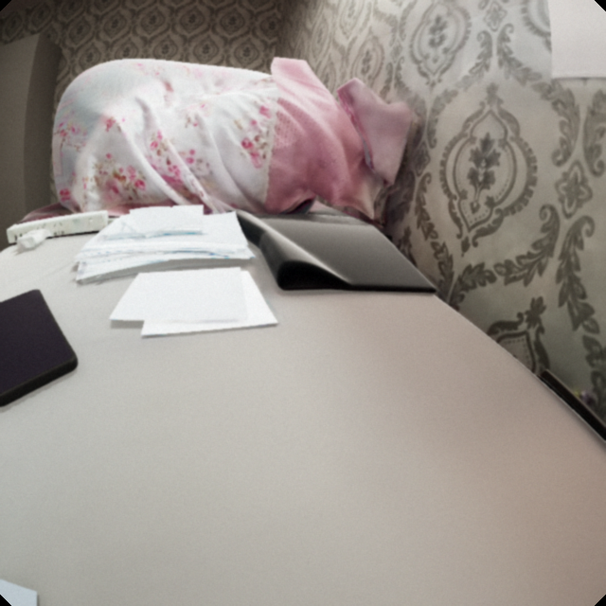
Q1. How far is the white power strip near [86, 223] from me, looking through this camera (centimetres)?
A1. The range from the camera to the white power strip near [86, 223] is 39.5 centimetres.

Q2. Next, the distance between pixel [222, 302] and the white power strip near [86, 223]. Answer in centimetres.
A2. The segment joining pixel [222, 302] and the white power strip near [86, 223] has a length of 37.3 centimetres.

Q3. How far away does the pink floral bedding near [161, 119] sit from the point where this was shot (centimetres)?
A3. Along the camera's viewing axis, the pink floral bedding near [161, 119] is 43.6 centimetres out.

